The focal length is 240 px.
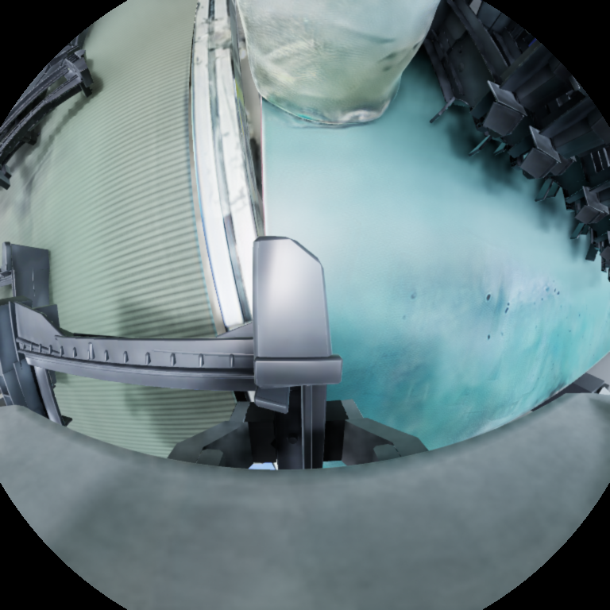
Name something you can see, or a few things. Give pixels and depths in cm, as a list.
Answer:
- dark housing [295, 353]: 4.8 cm

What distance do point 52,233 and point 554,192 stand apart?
1.931 ft

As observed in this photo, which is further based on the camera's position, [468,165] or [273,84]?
[468,165]

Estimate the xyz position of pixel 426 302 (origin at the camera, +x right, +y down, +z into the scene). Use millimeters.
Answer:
(98, -2, 179)

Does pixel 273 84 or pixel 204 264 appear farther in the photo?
pixel 204 264

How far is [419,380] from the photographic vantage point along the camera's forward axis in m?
0.190

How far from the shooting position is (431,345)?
18.5cm

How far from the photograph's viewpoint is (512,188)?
0.551 ft

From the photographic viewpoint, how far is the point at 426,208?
16.6 cm

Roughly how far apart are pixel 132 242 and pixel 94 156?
0.401 ft

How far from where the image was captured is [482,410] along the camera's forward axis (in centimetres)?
20.6

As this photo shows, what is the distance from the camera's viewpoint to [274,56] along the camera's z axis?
0.302 ft

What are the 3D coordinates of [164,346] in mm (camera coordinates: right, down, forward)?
(-43, 13, 66)

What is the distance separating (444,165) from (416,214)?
5.9cm

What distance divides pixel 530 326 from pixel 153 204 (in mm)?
411

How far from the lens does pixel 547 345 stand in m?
0.204

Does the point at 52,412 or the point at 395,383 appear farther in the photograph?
the point at 395,383

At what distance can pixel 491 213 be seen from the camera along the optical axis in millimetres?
171
